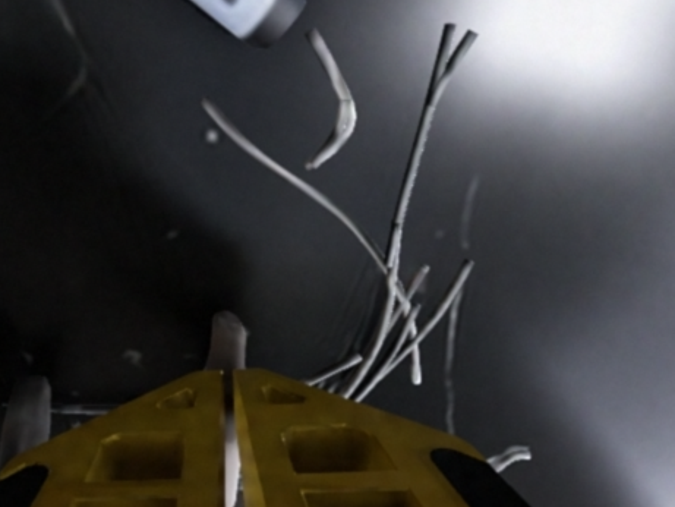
- Depth reading at the thin forked strand at pixel (438,82)? Tell me briefly.
- About 7.6 cm from the camera.
- Distance from the white strand at pixel (377,374) to the thin forked strand at pixel (438,82)? Tell me briefly.
- Approximately 5.6 cm.
- As seen in the photo, which lies farther from the camera: pixel (117,422) or the white strand at pixel (377,374)? Answer in a sentence.
- I'd go with the white strand at pixel (377,374).
- From the camera's viewpoint, is pixel (68,367) closer in than pixel (453,387)? True or false?
- True.
